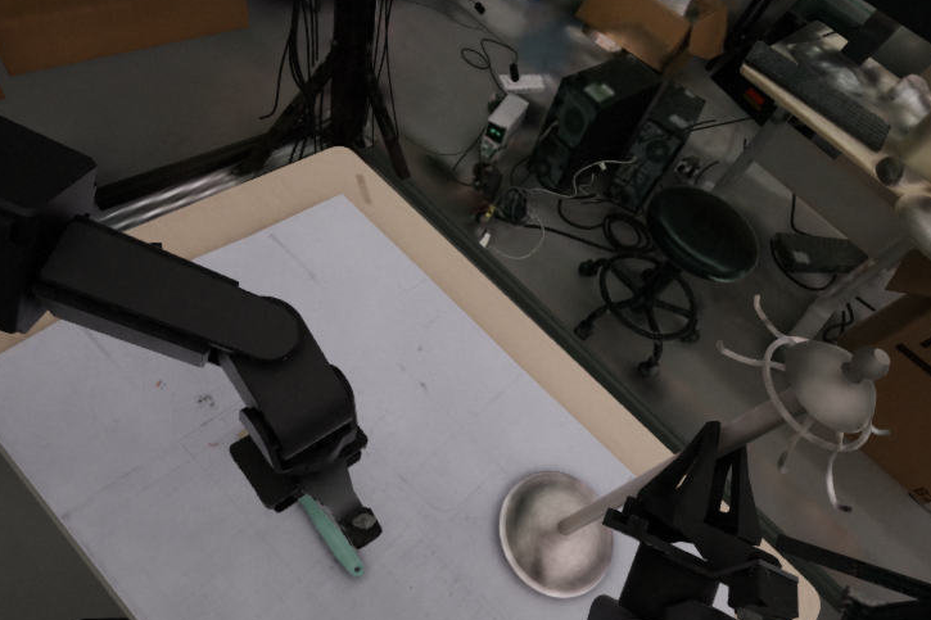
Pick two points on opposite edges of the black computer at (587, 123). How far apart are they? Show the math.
Actual size ≈ 51.1 cm
Edges: (549, 188), (628, 54)
Size in pixels = sqrt((628 - 549)^2 + (188 - 54)^2) = 156 px
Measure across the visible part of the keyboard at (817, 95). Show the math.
Actual size ≈ 41.8 cm
Edges: (750, 50), (884, 139)
Size in pixels = sqrt((884 - 750)^2 + (139 - 50)^2) = 161 px
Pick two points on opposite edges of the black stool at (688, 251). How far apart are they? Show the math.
Actual size ≈ 42.3 cm
Edges: (619, 321), (734, 207)
Size in pixels = sqrt((734 - 619)^2 + (321 - 207)^2) = 162 px
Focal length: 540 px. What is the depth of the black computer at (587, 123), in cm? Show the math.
Distance from the camera = focal length * actual size / size in pixels = 540 * 51.1 / 156 = 176.9 cm
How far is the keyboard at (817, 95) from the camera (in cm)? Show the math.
Distance from the camera = focal length * actual size / size in pixels = 540 * 41.8 / 161 = 140.2 cm
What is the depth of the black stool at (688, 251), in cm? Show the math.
Distance from the camera = focal length * actual size / size in pixels = 540 * 42.3 / 162 = 141.0 cm
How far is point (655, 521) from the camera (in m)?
0.40
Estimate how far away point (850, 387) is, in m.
0.30
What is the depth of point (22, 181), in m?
0.30
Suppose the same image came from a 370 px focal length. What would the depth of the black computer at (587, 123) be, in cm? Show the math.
Distance from the camera = focal length * actual size / size in pixels = 370 * 51.1 / 156 = 121.2 cm
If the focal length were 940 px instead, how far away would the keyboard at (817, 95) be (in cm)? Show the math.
Distance from the camera = focal length * actual size / size in pixels = 940 * 41.8 / 161 = 244.0 cm
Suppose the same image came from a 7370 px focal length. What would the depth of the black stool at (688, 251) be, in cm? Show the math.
Distance from the camera = focal length * actual size / size in pixels = 7370 * 42.3 / 162 = 1924.4 cm
